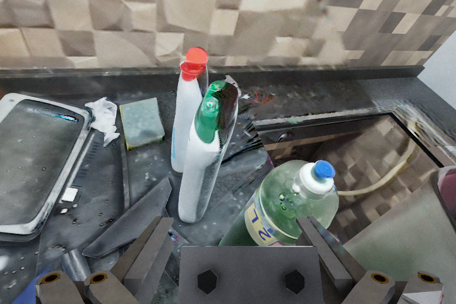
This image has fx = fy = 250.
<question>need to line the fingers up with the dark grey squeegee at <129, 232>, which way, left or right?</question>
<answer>My answer: left.</answer>
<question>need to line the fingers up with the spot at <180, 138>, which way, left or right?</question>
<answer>My answer: left.</answer>
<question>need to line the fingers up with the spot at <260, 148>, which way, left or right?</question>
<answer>My answer: right.</answer>
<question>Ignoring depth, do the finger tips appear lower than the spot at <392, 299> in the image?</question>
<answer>No.</answer>
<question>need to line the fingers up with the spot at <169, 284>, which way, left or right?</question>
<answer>My answer: left.</answer>
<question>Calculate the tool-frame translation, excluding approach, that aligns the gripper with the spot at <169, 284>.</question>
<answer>The gripper should go 9.2 cm to the left and 17.7 cm down.</answer>
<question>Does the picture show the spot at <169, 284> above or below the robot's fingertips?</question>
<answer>The spot at <169, 284> appears below the robot's fingertips in the picture.</answer>
